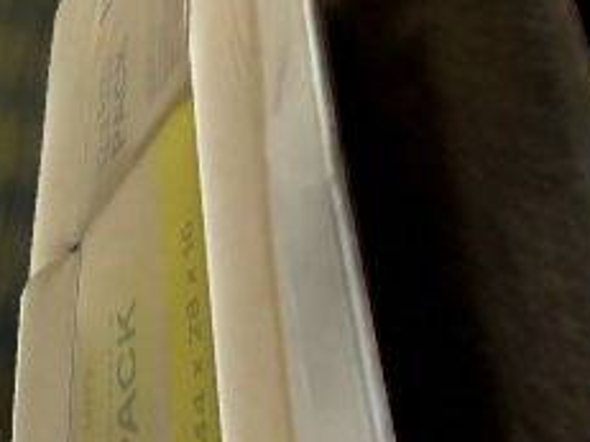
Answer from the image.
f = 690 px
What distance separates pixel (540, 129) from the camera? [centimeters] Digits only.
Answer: 14.5
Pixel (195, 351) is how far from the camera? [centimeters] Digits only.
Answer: 24.7
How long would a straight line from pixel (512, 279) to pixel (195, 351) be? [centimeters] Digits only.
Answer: 13.6
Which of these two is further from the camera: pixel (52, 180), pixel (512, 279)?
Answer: pixel (52, 180)
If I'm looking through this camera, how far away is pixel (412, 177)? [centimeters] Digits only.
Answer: 17.7
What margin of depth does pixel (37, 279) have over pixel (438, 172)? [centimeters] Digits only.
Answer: 25.8
